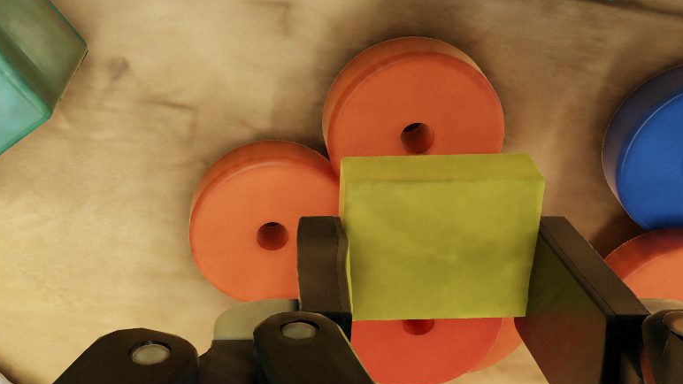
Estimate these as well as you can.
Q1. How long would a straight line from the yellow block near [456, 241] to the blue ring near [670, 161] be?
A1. Roughly 7.3 cm

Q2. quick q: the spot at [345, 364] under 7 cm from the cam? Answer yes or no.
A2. No

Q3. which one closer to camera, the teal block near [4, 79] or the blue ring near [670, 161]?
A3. The teal block

